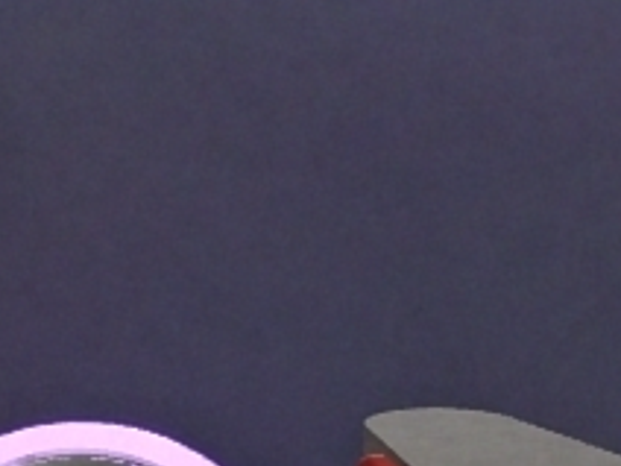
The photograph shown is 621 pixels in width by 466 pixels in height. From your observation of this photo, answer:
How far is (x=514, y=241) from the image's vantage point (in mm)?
257

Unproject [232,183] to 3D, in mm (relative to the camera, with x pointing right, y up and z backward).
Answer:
(-16, 10, -263)

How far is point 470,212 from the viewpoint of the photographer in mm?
262

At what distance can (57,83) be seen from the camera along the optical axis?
28.2cm

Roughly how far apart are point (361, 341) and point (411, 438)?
77mm

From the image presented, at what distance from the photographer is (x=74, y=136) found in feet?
0.887

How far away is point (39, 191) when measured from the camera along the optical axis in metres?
0.257

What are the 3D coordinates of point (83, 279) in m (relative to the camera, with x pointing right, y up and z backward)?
(-0.042, -0.009, -0.241)

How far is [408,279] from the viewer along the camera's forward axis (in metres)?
0.248

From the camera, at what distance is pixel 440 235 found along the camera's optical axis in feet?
0.843

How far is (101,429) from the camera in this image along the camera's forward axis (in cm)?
19.0

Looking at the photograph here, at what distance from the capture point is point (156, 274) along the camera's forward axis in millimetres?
244

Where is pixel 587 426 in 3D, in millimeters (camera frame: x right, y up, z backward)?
(45, -32, -226)
